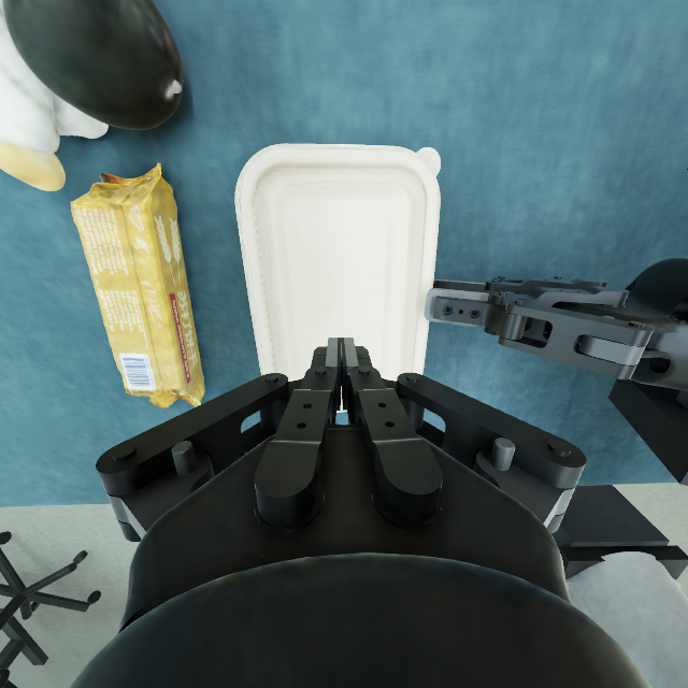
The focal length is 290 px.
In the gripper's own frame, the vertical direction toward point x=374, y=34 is up.
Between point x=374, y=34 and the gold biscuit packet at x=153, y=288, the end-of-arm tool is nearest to the gold biscuit packet at x=153, y=288.
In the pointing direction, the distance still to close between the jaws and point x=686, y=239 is 12.1 cm.
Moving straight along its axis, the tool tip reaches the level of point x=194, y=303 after 12.6 cm.
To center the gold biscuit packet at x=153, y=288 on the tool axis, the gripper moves 13.4 cm left and 2.2 cm up.
